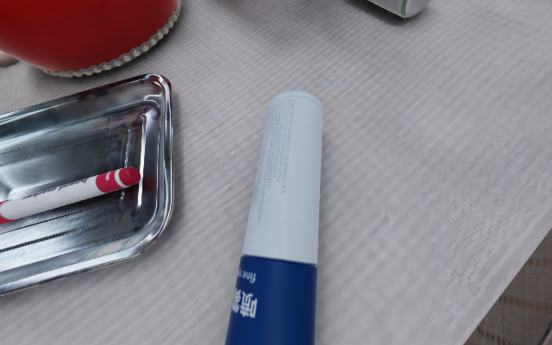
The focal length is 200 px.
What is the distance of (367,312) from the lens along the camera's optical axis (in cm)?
11.8

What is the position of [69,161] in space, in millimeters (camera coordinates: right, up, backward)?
(-203, 11, -196)

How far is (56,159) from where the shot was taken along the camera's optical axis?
199 mm

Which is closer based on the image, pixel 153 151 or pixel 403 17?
pixel 153 151

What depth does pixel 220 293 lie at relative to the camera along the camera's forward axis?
0.130 m

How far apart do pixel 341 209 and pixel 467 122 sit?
5.04 inches

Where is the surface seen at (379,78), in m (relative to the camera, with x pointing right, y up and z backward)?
(0.101, 0.092, -0.194)

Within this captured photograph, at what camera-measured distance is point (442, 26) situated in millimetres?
214

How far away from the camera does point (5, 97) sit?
0.847 feet

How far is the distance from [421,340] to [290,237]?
96 mm

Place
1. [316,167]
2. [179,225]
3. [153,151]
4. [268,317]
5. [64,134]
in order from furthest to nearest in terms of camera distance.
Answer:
1. [64,134]
2. [153,151]
3. [179,225]
4. [316,167]
5. [268,317]

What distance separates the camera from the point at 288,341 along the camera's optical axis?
8.3 cm

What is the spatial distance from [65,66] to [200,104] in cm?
16.9

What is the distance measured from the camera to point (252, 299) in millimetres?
91

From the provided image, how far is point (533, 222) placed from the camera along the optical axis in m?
0.128

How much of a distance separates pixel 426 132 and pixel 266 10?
255 mm

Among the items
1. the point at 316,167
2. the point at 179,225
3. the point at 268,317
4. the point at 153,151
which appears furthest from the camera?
the point at 153,151

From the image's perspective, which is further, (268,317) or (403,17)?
(403,17)

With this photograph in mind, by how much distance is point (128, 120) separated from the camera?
0.208m

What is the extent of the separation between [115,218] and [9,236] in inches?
3.73

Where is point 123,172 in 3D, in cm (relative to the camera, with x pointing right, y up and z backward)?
(-12.4, 0.0, -16.1)

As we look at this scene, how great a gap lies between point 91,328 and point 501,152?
31.6 centimetres

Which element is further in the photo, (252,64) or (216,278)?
(252,64)
